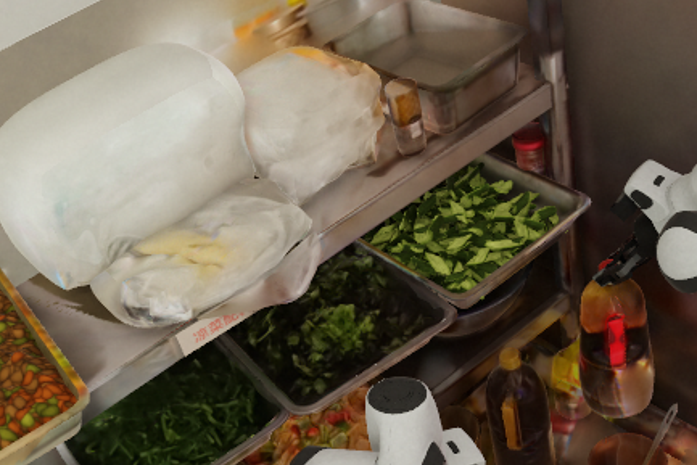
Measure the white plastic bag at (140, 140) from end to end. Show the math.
True span ~ 36.1 cm
Edge pixels: (4, 228), (236, 79)
Apparent span = sqrt((236 - 4)**2 + (228 - 79)**2) = 276 px
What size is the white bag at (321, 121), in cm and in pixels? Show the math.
True span ~ 20.1 cm
Edge pixels: (245, 133), (383, 112)
Apparent span = sqrt((383 - 245)**2 + (133 - 112)**2) = 140 px
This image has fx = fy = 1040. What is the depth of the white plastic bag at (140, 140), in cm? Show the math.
Depth = focal length * true span / apparent span = 1040 * 36.1 / 276 = 136.0 cm
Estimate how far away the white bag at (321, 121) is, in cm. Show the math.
Depth = focal length * true span / apparent span = 1040 * 20.1 / 140 = 149.3 cm
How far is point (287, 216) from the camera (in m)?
1.375
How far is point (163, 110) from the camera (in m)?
1.332
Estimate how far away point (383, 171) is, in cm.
149.8
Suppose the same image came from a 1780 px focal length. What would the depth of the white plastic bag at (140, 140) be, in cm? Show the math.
Depth = focal length * true span / apparent span = 1780 * 36.1 / 276 = 232.8 cm
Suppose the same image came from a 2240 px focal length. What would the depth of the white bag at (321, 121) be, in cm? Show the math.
Depth = focal length * true span / apparent span = 2240 * 20.1 / 140 = 321.6 cm
